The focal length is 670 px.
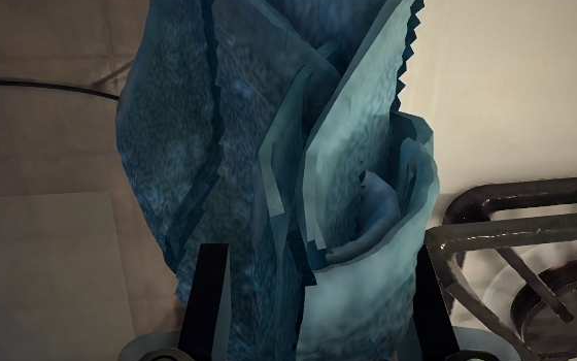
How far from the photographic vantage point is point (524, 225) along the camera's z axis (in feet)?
1.166

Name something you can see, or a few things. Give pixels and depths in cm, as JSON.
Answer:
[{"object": "stove grate", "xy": [464, 211], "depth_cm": 37.7}]

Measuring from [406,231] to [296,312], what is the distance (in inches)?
2.26

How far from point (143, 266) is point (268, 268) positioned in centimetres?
153.7

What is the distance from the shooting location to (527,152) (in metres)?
0.371

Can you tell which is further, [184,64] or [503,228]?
[503,228]

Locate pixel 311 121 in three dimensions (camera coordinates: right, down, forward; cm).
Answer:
(0.4, -1.1, 12.3)

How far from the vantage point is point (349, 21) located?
4.90 inches

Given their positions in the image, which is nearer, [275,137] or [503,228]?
[275,137]

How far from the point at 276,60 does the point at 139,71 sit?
0.093 m

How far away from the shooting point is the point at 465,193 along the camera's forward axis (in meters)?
0.379

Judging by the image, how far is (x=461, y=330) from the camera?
0.134m

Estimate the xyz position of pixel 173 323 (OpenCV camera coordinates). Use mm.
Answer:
(-301, 374, 1755)

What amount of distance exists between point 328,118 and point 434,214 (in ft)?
0.969

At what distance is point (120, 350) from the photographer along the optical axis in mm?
1793

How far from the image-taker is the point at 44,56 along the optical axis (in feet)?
4.145

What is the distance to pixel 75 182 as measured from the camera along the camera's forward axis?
1.446 m

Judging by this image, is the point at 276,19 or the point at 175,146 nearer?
the point at 276,19
